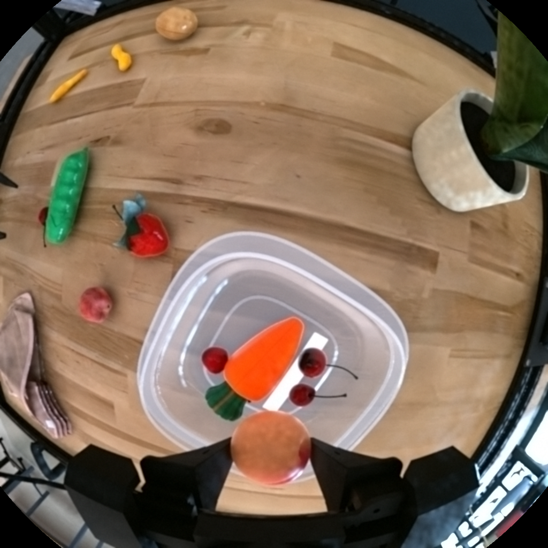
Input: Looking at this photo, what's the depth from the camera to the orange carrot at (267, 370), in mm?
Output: 150 mm
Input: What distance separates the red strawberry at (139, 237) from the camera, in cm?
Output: 15.2 cm
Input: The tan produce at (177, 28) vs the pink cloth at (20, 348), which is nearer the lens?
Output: The tan produce
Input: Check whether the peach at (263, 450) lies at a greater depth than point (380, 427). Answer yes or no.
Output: No
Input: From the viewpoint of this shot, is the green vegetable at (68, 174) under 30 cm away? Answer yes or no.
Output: Yes
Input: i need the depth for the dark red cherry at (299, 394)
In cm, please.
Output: 17.0 cm
